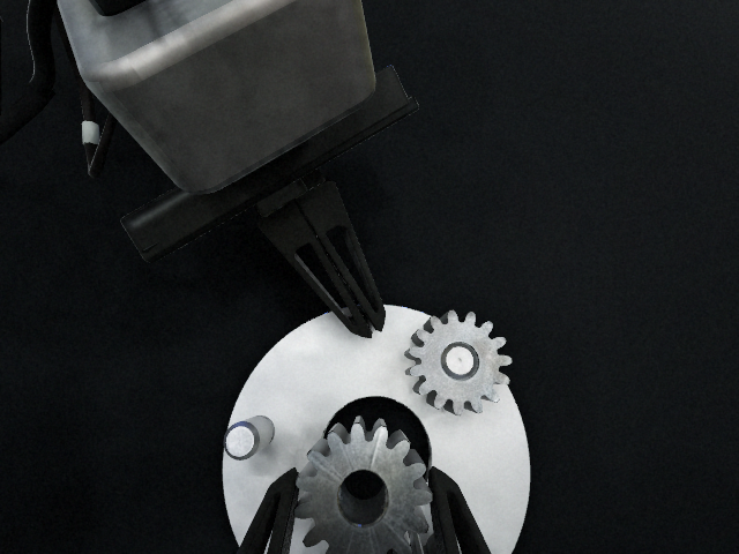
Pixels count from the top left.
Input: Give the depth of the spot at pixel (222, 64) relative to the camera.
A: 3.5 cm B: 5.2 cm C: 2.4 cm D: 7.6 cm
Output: B: 5.2 cm
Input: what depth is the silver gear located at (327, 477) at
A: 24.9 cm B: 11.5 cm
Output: B: 11.5 cm
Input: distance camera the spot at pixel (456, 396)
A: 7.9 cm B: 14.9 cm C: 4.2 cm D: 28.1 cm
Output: B: 14.9 cm
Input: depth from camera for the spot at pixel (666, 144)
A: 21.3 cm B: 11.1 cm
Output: A: 21.3 cm
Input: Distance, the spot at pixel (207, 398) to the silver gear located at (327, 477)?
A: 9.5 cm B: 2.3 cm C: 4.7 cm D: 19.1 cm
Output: A: 9.5 cm
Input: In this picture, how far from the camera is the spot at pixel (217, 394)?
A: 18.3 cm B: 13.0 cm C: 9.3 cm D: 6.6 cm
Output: A: 18.3 cm
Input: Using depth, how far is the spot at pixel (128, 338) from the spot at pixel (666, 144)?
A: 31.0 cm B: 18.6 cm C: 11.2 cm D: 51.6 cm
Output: A: 31.0 cm
